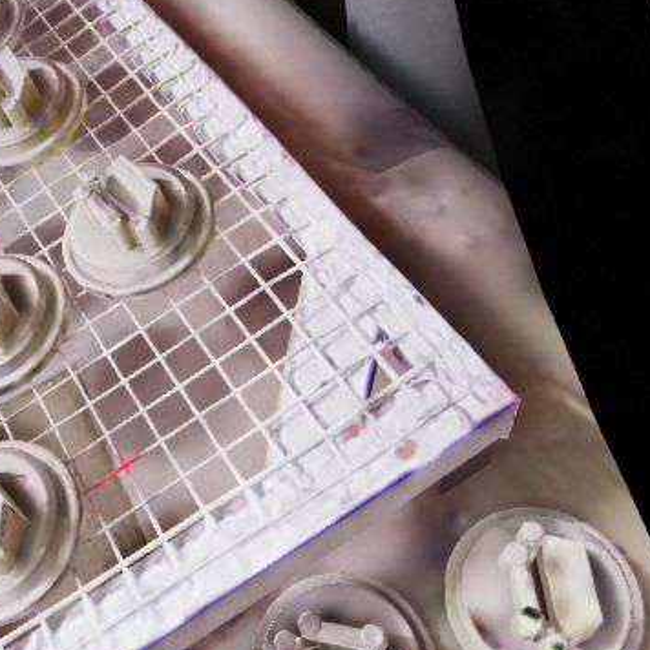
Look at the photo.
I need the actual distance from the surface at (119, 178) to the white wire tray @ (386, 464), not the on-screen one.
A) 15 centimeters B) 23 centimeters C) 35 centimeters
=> A) 15 centimeters
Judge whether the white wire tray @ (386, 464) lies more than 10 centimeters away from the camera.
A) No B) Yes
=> B) Yes
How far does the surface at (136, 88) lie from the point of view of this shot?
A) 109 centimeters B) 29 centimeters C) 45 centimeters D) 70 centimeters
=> C) 45 centimeters
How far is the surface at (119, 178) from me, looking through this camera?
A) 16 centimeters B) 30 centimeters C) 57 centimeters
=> B) 30 centimeters
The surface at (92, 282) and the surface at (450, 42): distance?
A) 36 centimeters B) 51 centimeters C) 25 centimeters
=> A) 36 centimeters
